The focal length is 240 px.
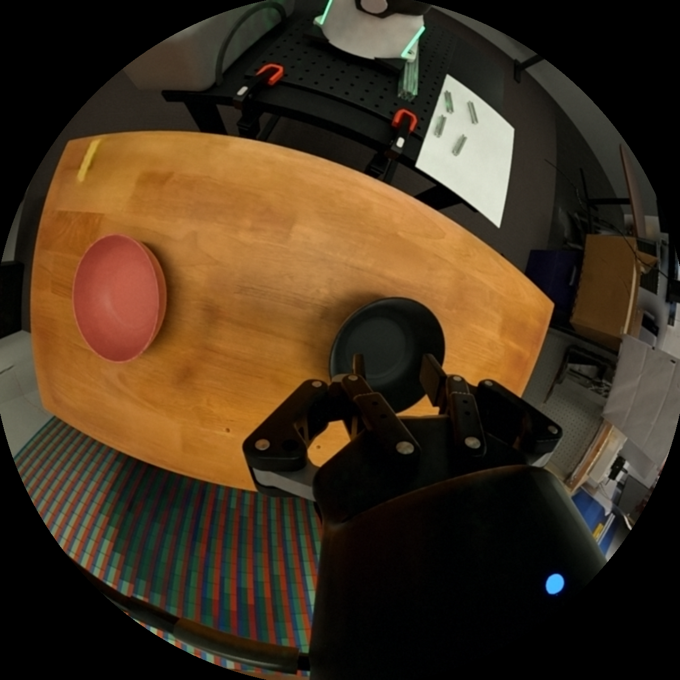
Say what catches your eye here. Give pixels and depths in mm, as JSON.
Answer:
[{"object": "pink bowl", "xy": [118, 285], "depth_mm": 244}, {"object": "clamp", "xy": [248, 88], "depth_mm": 170}]

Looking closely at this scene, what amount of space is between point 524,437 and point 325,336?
28.8 cm

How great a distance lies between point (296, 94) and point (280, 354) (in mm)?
405

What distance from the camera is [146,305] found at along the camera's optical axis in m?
0.265

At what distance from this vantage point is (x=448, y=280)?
0.361 m

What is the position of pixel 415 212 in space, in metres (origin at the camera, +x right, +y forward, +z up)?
(0.115, 0.318, 0.194)

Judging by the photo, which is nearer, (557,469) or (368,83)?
(368,83)

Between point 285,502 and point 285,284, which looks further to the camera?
point 285,502

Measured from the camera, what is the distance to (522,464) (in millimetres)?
62

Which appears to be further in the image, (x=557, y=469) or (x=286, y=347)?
(x=557, y=469)

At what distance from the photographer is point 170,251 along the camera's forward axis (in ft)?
0.846

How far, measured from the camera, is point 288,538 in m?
0.484

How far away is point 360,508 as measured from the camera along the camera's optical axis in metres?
0.055

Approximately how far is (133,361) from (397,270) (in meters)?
0.440

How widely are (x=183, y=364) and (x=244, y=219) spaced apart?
22.6cm

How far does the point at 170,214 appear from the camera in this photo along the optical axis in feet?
0.795

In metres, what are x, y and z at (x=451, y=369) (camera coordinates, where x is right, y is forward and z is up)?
(0.209, 0.412, -0.055)

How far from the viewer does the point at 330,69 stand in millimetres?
201
